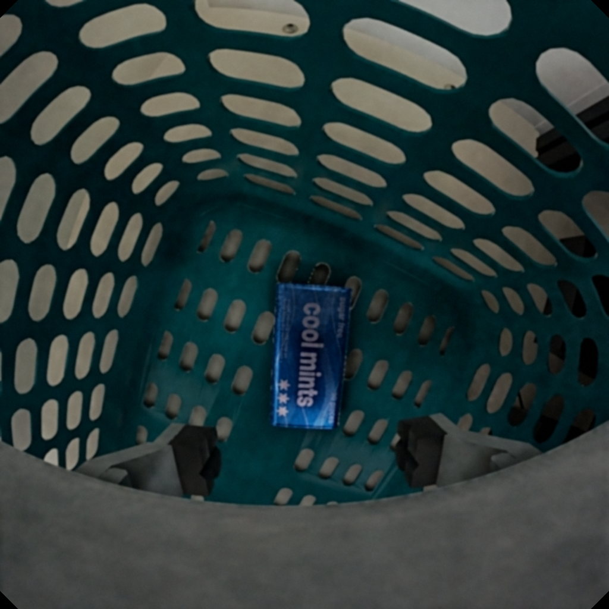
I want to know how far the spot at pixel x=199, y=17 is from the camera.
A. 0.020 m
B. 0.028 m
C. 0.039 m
C. 0.039 m
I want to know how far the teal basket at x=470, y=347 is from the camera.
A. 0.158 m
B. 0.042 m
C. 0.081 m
A. 0.158 m
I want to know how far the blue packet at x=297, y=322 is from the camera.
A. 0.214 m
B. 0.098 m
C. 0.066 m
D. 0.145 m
D. 0.145 m
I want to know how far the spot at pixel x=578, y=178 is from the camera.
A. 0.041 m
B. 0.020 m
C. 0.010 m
A. 0.041 m
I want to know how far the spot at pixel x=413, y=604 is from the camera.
0.016 m
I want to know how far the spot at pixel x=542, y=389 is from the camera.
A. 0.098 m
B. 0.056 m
A. 0.098 m
